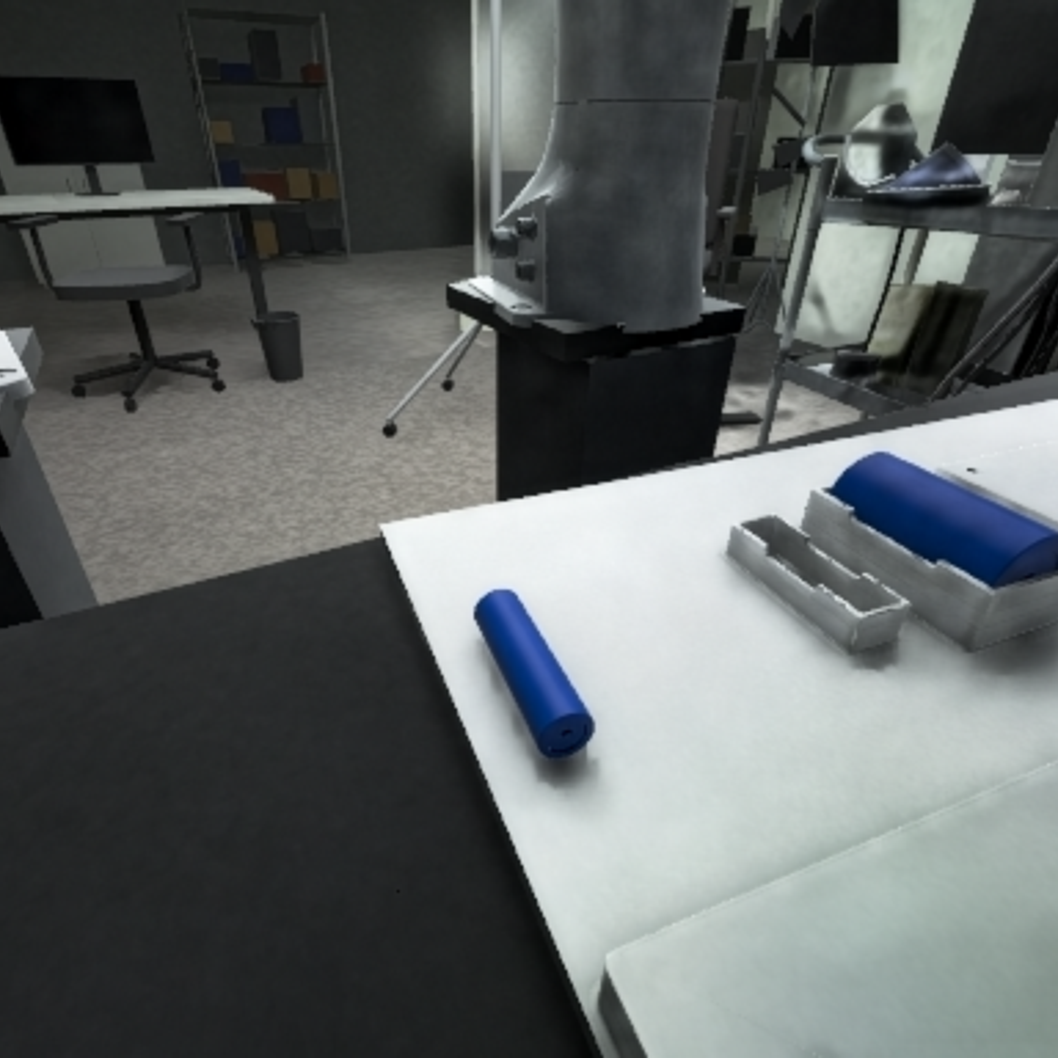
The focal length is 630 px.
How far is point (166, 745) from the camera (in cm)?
16.1
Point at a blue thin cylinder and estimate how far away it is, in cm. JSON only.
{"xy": [560, 706], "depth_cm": 14.4}
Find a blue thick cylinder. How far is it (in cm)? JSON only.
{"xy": [905, 494], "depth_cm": 19.7}
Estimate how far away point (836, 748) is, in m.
0.15
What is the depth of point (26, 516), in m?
0.37
